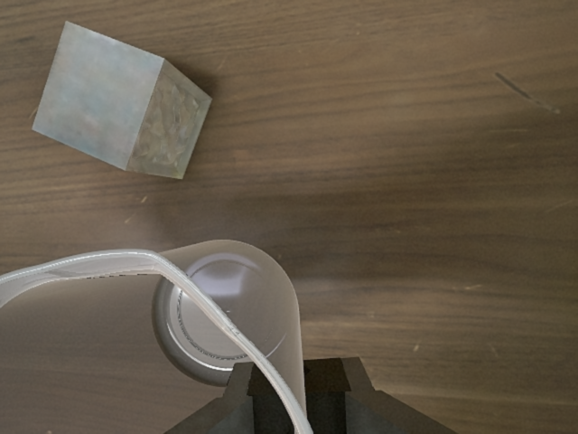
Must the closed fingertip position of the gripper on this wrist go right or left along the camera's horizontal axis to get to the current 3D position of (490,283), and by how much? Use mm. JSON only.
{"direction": "right", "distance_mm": 108}

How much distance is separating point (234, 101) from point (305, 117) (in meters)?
0.044

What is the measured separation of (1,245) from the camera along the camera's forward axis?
21.6cm

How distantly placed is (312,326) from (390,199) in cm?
8.7

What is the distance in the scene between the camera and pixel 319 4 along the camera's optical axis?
17.7 cm

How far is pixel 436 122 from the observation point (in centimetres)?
17.0

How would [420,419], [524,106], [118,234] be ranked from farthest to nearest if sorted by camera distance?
1. [118,234]
2. [524,106]
3. [420,419]

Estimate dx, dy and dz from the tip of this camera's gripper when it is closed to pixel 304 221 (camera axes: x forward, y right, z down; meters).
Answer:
(0.099, 0.007, -0.042)

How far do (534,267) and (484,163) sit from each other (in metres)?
0.061

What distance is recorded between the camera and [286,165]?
0.183 m

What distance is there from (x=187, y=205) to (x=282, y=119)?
0.078 metres

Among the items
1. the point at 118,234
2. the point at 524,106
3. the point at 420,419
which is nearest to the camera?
the point at 420,419

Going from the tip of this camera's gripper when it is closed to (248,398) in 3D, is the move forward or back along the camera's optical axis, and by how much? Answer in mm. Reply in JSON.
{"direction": "back", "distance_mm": 20}

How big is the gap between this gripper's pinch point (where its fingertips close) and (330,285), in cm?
10.1

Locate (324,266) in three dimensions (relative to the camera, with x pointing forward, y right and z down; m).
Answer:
(0.183, 0.021, 0.029)

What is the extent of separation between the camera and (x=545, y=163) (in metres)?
0.163

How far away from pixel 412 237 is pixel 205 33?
17.1cm

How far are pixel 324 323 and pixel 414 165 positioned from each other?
0.104 meters

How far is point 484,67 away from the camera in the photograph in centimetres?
16.5

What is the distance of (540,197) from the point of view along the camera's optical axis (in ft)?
0.539

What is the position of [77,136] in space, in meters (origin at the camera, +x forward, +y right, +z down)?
(0.143, -0.098, -0.037)

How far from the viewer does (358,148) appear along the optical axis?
6.97 inches

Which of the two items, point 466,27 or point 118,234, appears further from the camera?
point 118,234

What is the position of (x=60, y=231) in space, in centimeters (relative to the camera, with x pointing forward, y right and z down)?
(20.8, -15.3, 1.0)

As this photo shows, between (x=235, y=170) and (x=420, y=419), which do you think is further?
(x=235, y=170)

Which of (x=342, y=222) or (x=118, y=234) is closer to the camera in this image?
(x=342, y=222)

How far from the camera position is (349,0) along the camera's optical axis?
6.85 inches
